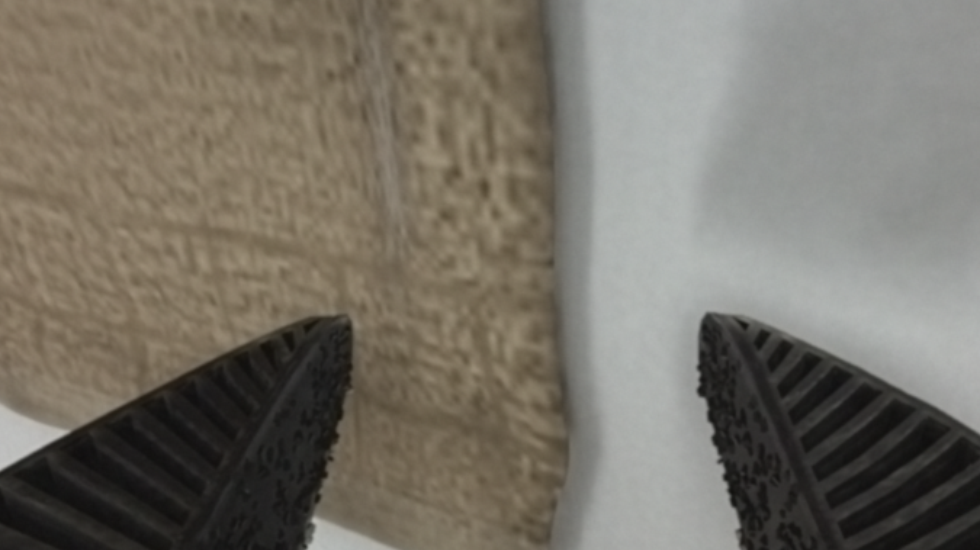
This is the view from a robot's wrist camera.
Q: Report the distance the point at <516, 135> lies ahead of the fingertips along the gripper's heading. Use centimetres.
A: The point at <516, 135> is 1.9 cm ahead.
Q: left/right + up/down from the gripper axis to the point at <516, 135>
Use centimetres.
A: Shift 0.2 cm left and 1.8 cm up.
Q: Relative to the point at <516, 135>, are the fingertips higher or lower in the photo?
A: In the photo, the fingertips appear lower than the point at <516, 135>.
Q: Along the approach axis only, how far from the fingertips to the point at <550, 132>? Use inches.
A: 0.7 in in the pointing direction.
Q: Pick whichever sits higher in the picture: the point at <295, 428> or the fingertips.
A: In the picture, the fingertips appear higher than the point at <295, 428>.
